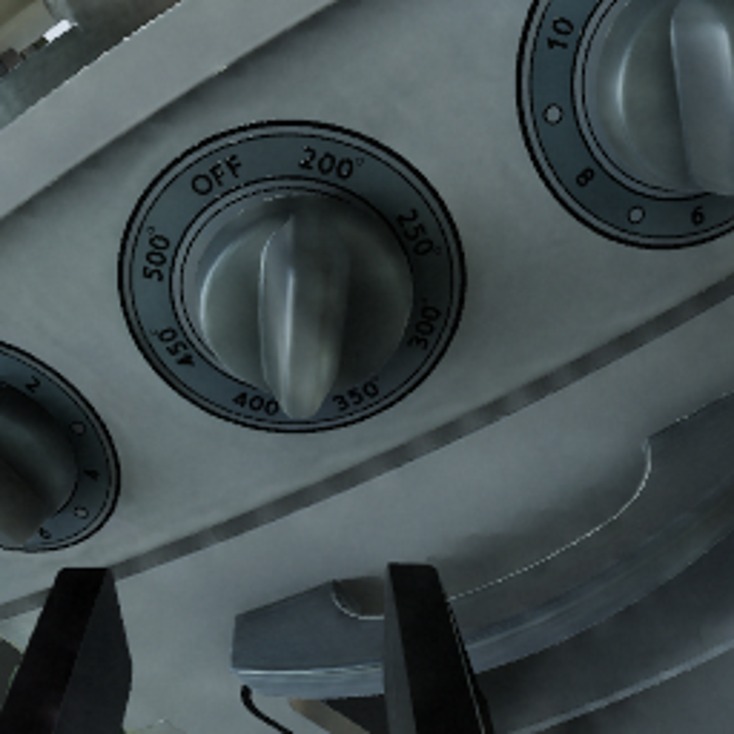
please estimate depth for the spot at pixel (110, 322)
The spot at pixel (110, 322) sits about 12.4 cm away.
Of the spot at pixel (322, 233) and the spot at pixel (500, 399), which is a longer way from the camera?
The spot at pixel (500, 399), by depth.
depth check: the spot at pixel (488, 620) vs the spot at pixel (110, 87), which is farther
It would be the spot at pixel (488, 620).
